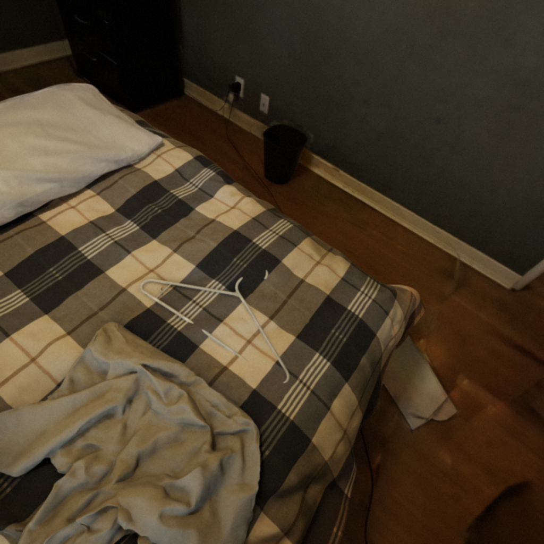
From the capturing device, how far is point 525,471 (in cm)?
130.0

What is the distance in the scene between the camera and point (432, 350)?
1559mm

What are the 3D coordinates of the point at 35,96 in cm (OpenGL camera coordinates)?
(-74.4, 55.2, -105.9)

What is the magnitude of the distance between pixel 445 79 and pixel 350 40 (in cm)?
50.8

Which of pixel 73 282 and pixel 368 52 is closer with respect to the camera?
pixel 73 282

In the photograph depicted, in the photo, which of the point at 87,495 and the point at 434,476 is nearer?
the point at 87,495

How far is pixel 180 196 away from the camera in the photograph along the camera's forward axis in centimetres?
101.8

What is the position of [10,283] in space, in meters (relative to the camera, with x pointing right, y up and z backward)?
(-0.617, -0.027, -0.796)

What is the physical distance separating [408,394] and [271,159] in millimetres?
1417

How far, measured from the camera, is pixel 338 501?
749 mm

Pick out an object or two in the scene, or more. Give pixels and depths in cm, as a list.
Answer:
- white pillow [84,141]: 97.9 cm
- white clothes hanger [249,311]: 81.8 cm
- waste bin [279,148]: 187.0 cm

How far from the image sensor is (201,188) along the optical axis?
1.057 meters

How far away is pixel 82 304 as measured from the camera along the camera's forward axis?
0.788 meters

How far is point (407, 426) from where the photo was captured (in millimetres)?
1340

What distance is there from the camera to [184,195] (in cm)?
102.3

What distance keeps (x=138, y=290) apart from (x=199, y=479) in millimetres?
444

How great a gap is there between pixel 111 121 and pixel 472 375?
1743 millimetres

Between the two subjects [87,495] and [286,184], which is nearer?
[87,495]
